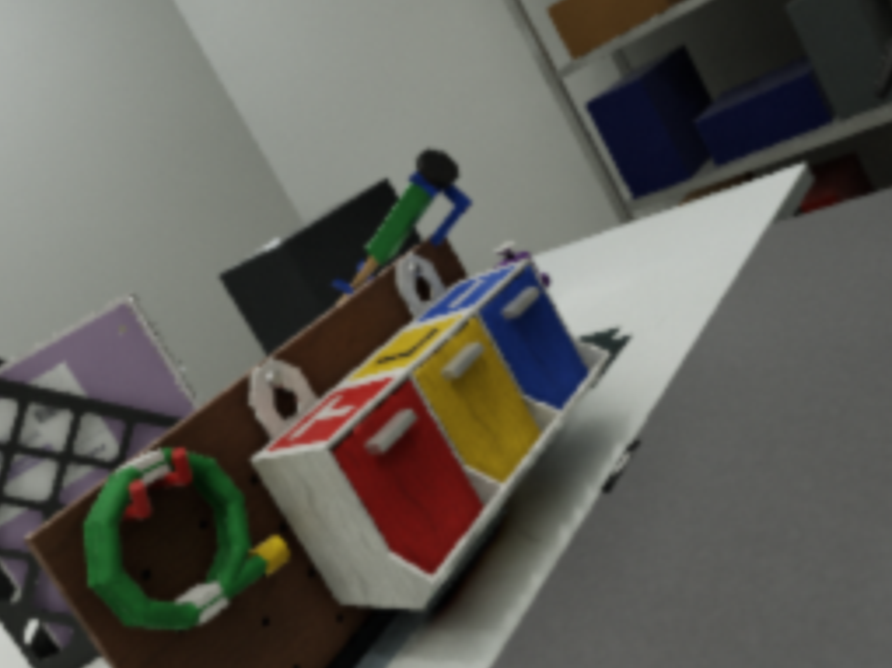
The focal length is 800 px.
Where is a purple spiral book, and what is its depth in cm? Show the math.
Pixel: (75, 358)
Endpoints: (92, 398), (114, 300)
Size in the image = sqrt((114 - 92)^2 + (398 - 300)^2) = 100 px
Physical size: about 8.7 cm
Distance = focal length * physical size / size in the image = 800 * 8.7 / 100 = 69.6 cm
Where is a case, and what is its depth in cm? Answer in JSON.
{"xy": [313, 515], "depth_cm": 45.6}
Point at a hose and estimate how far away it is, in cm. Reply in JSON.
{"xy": [239, 568], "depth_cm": 41.9}
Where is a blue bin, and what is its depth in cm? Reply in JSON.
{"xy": [554, 365], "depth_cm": 56.5}
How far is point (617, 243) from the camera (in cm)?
106.4
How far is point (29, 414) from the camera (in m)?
0.68
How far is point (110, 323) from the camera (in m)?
0.69
